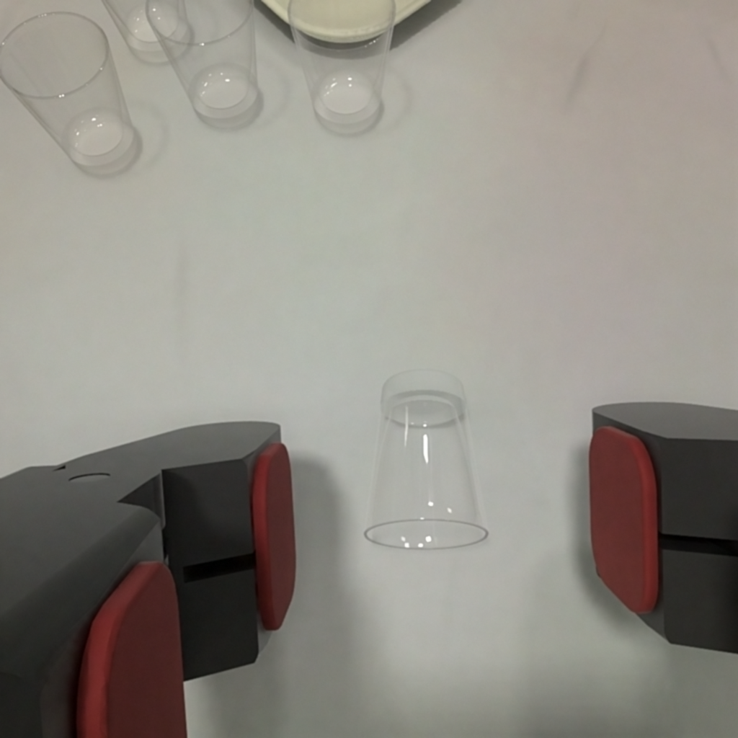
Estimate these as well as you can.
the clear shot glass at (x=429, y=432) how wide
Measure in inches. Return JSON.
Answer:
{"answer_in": 1.1}
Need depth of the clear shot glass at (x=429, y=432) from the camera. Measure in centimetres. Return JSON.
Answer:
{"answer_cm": 18.9}
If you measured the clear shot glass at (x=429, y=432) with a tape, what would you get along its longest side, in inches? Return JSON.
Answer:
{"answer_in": 2.0}
